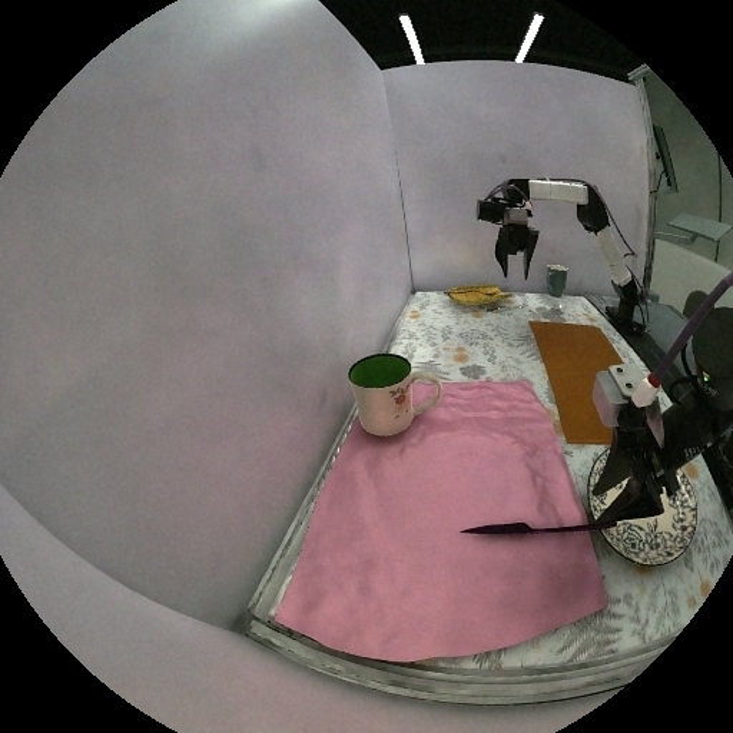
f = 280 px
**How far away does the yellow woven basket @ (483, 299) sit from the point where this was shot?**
84.5 cm.

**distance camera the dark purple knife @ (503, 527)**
29.0 cm.

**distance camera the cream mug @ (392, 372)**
50.8 cm.

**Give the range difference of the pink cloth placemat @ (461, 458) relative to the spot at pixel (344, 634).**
19.6 cm.

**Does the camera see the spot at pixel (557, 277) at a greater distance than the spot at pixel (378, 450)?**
Yes.

